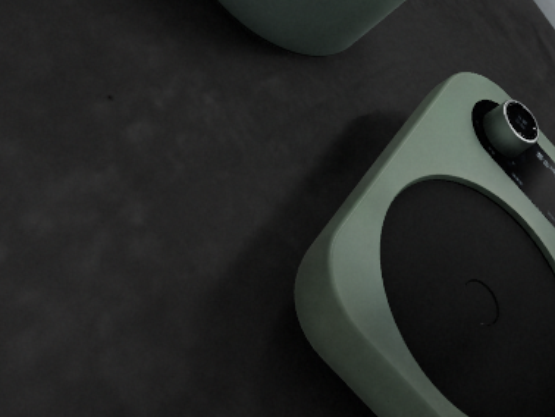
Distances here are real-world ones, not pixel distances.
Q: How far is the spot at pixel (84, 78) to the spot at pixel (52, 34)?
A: 2.9 cm
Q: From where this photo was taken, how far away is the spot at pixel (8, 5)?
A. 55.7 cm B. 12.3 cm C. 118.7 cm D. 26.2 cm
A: A
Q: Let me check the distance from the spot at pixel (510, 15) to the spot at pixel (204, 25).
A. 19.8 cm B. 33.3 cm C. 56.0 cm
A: B
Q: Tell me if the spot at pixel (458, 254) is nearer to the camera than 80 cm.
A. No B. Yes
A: B
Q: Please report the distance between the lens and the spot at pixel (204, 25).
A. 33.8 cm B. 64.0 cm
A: B
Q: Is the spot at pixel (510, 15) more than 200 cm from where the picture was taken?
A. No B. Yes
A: A
